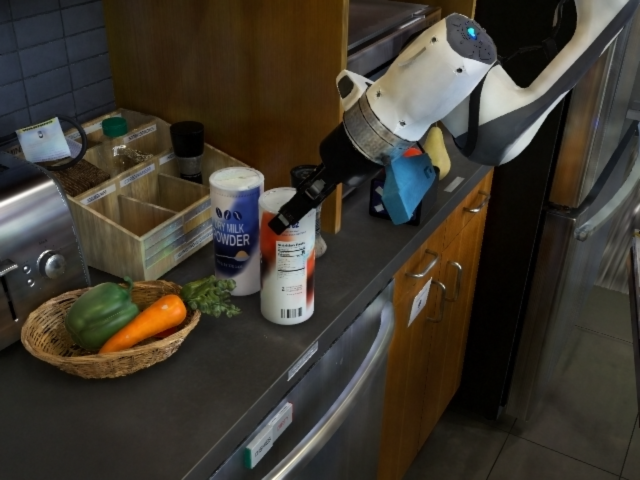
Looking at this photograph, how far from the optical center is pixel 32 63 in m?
1.201

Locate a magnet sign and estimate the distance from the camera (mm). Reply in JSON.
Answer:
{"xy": [258, 450], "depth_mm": 904}

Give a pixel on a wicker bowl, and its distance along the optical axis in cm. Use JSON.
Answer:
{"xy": [128, 365], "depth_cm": 89.6}

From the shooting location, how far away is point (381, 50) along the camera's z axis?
1.318m

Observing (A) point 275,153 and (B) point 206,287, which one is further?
(A) point 275,153

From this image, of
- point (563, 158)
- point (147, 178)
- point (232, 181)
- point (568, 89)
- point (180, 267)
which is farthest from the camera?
point (563, 158)

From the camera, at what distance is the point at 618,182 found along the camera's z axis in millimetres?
2320

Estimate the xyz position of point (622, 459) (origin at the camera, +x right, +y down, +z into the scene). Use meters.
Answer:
(0.815, 0.591, 1.959)

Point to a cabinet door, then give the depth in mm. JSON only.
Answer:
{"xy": [436, 399], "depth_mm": 1839}

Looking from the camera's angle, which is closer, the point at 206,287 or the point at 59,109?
the point at 206,287

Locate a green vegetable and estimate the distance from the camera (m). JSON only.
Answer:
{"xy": [103, 316], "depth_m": 0.917}

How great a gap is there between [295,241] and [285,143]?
0.312 m

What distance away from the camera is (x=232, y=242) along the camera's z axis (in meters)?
1.040

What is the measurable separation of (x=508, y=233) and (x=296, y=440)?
939 mm

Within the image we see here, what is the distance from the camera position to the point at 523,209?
1.725 metres

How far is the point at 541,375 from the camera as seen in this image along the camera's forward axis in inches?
76.68

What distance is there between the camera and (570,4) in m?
1.484

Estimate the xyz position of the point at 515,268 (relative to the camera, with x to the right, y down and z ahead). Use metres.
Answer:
(0.485, 0.071, 1.802)

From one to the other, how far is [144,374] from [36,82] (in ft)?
1.901

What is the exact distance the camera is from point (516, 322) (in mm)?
1867

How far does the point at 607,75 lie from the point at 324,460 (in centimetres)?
97.7

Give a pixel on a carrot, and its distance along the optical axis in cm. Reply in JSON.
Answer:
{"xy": [159, 321], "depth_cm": 92.8}
